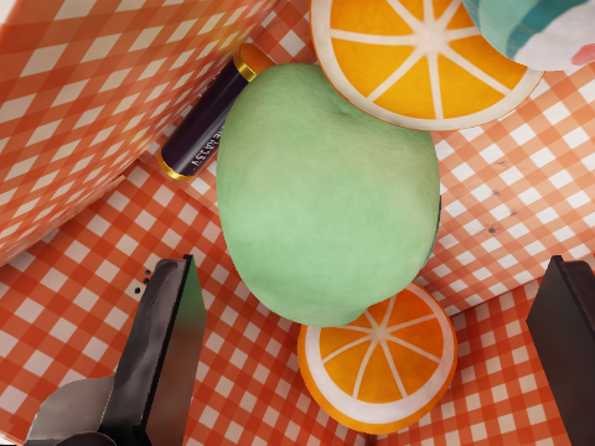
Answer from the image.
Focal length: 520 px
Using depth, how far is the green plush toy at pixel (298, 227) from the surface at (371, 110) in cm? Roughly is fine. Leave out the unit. 3
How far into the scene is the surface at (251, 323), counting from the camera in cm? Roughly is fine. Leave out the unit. 19
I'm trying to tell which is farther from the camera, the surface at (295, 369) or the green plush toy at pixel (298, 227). surface at (295, 369)
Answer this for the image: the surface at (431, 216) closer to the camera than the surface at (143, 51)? no
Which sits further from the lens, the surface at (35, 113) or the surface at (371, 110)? surface at (371, 110)
